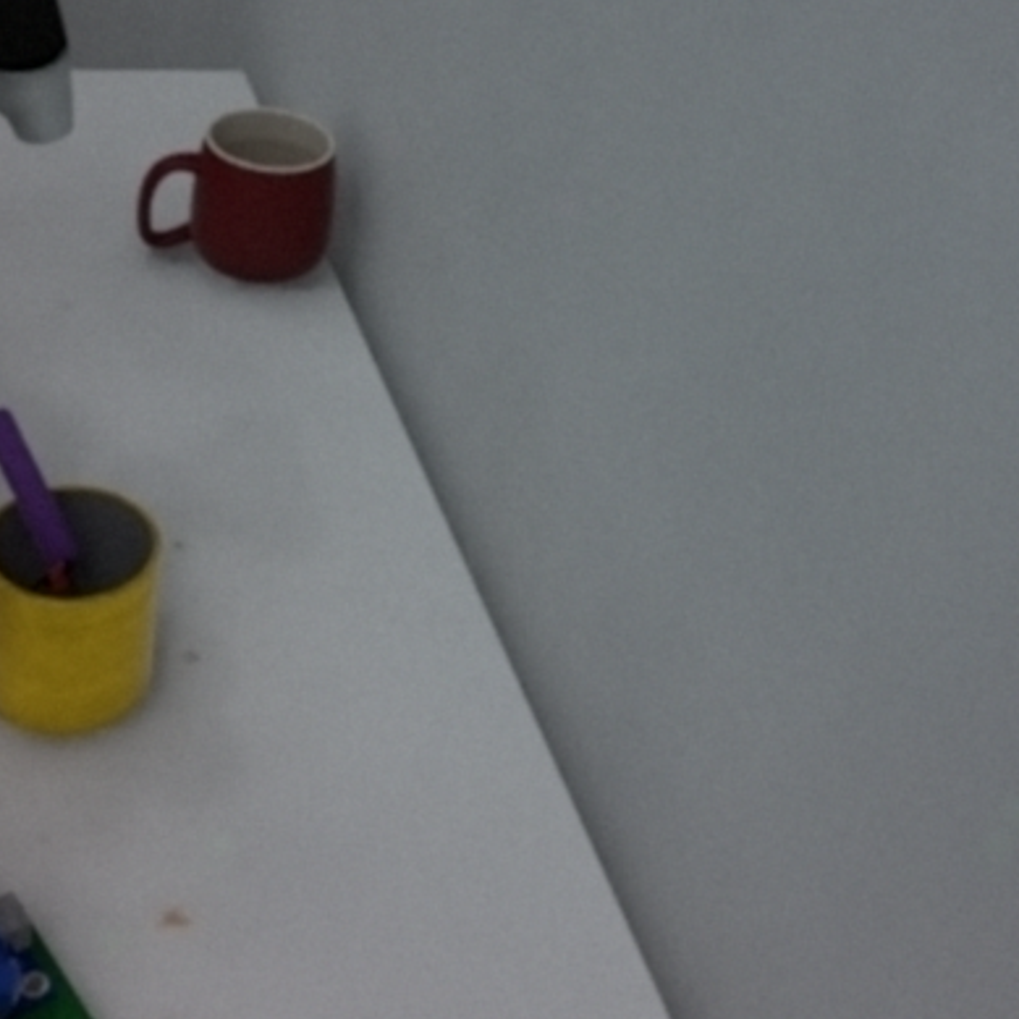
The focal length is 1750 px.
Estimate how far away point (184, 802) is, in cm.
74.8
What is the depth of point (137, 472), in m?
0.920
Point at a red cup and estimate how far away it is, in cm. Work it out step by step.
Position in the image: (250, 182)
Endpoints: (145, 172), (335, 210)
Apparent span = √((335 − 145)² + (210 − 172)²) = 194 px
Actual span ≈ 11.6 cm
Distance = focal length × actual span ÷ apparent span = 1750 × 11.6 ÷ 194 = 104.6 cm
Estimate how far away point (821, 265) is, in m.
0.585
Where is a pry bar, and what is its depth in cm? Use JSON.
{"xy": [37, 501], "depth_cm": 75.9}
